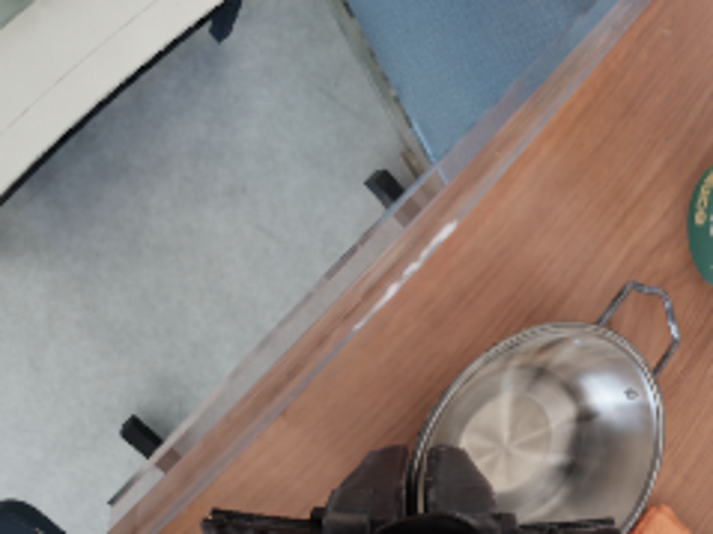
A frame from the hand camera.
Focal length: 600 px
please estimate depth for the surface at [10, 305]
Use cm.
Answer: 76.7 centimetres, roughly.
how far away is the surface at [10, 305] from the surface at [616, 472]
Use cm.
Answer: Straight line: 81.8 centimetres.
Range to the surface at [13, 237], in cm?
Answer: Looks like 76.2 centimetres.
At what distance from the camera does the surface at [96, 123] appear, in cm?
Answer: Close to 78.4 centimetres.
